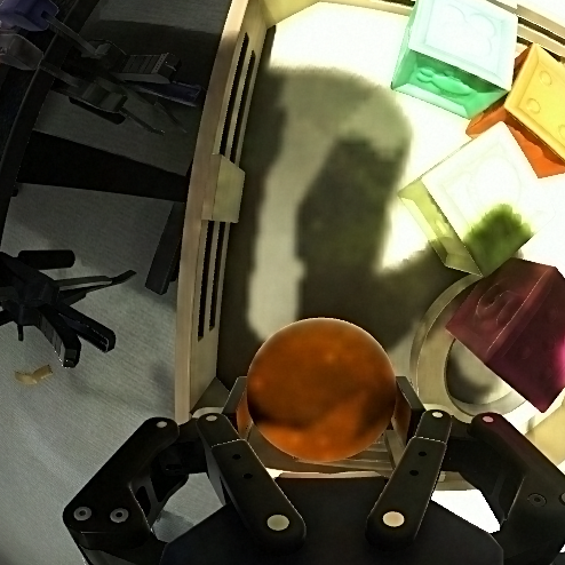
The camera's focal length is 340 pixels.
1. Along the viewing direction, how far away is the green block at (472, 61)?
117 millimeters
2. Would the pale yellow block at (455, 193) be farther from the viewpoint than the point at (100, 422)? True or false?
False
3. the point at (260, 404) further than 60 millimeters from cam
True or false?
True
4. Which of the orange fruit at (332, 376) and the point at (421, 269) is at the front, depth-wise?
The orange fruit at (332, 376)
